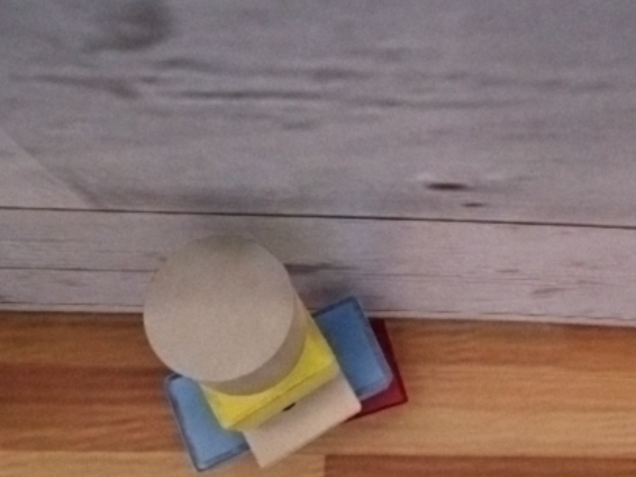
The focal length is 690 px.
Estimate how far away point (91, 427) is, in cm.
24.3
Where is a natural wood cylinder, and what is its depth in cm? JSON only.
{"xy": [230, 308], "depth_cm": 12.8}
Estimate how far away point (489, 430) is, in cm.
25.3
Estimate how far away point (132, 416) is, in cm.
24.5
